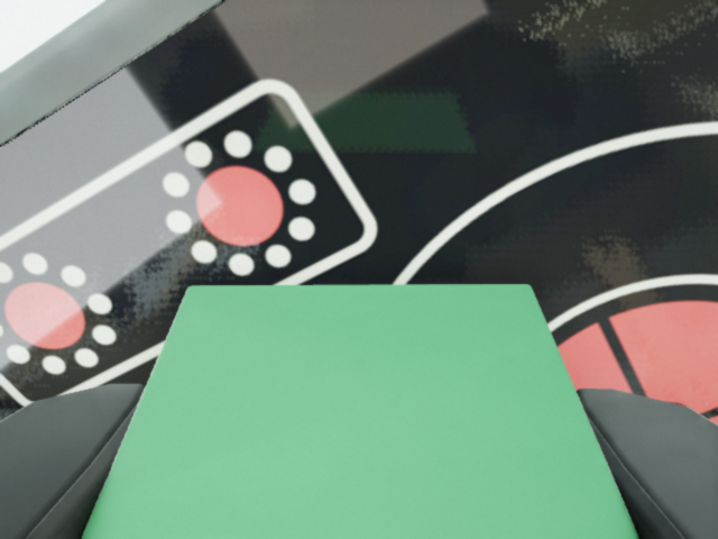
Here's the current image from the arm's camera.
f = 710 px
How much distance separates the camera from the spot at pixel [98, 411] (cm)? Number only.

6.3

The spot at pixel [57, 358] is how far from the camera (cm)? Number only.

11.3

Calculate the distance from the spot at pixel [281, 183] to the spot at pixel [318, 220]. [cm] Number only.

0.8

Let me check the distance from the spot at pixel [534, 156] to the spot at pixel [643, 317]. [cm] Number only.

3.2

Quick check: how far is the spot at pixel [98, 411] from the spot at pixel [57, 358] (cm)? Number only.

5.6

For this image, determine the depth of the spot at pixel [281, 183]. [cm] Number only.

9.8

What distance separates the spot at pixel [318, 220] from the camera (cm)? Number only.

10.1

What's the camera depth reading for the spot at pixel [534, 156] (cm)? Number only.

9.6

